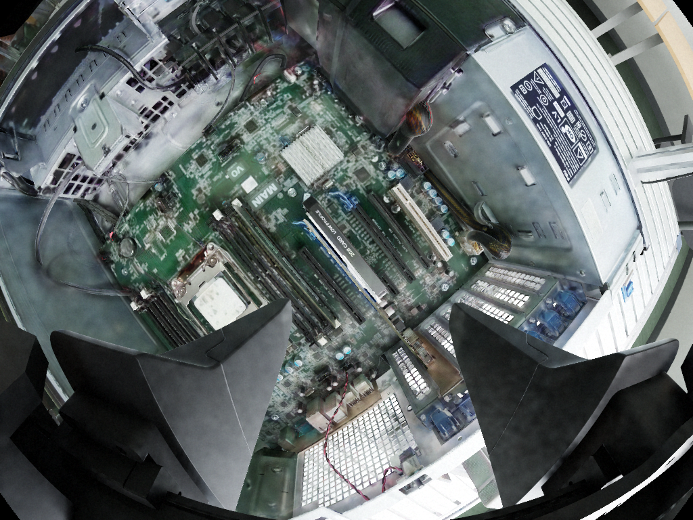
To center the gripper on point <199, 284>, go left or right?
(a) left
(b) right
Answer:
a
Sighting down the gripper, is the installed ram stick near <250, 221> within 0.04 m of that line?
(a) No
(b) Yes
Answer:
a
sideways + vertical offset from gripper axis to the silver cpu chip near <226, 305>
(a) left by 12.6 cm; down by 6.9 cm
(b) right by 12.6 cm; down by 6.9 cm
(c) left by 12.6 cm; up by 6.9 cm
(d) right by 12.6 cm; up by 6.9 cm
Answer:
a
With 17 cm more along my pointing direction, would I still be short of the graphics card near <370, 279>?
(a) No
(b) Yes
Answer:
a
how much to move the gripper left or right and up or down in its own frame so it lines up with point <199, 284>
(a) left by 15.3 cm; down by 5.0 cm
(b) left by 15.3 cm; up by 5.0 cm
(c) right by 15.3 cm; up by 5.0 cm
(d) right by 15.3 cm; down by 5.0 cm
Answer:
a
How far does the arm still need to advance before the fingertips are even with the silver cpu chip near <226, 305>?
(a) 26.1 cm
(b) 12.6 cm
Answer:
b
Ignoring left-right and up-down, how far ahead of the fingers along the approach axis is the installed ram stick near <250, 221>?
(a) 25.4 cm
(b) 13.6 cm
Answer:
b
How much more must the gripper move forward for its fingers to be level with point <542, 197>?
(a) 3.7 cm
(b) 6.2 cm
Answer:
b
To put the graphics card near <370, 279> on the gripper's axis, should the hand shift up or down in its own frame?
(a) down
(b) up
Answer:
a
